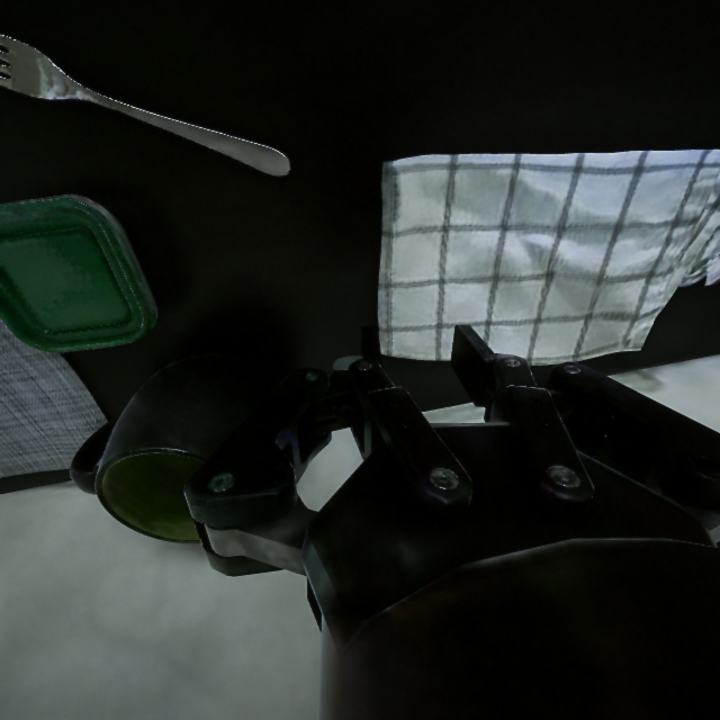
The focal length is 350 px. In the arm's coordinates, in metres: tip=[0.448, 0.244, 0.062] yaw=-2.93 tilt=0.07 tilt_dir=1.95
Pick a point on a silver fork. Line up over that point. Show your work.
Silver fork: pixel (33, 63)
Where the gripper would land: (391, 279)
Gap right in the picture ≈ -0.189 m
Gap up in the picture ≈ 0.116 m
Picture right, in the arm's axes = (cos(yaw), sin(yaw)) = (cos(-2.93), sin(-2.93)) = (-0.978, -0.210)
Picture up, in the arm's axes = (-sin(yaw), cos(yaw)) = (0.210, -0.978)
Move = gap right · picture right + gap up · picture up = -0.189 · (-0.978, -0.210) + 0.116 · (0.210, -0.978) = (0.209, -0.074) m
Goal = tip + move = (0.448, 0.244) + (0.209, -0.074) = (0.657, 0.170) m
Distance to move = √(0.209² + (-0.074)²) = 0.222 m
Already lined up (within 0.02 m)? 0.222 ≥ 0.02, so no
